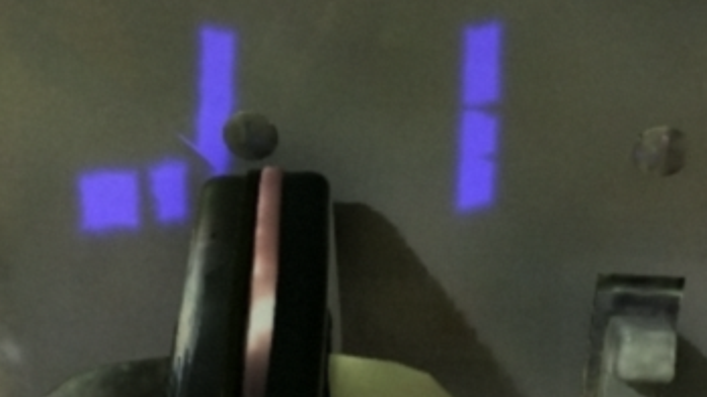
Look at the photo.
**Question:** How far into the scene is the spot at pixel column 564, row 33, counting from the camera? Reply in plain English.
**Answer:** From where the picture was taken, the spot at pixel column 564, row 33 is about 4.6 inches away.

**Question:** Next: the spot at pixel column 396, row 33 or the spot at pixel column 420, row 325, which is closer to the camera? Reply in plain English.
**Answer:** Depth-wise, of the spot at pixel column 396, row 33 and the spot at pixel column 420, row 325, the nearer is the spot at pixel column 396, row 33.

**Question:** How much more remote from the camera is the spot at pixel column 195, row 146 than the spot at pixel column 205, row 379? Reply in plain English.
**Answer:** Relative to the spot at pixel column 205, row 379, the spot at pixel column 195, row 146 is further back by 1.2 inches.

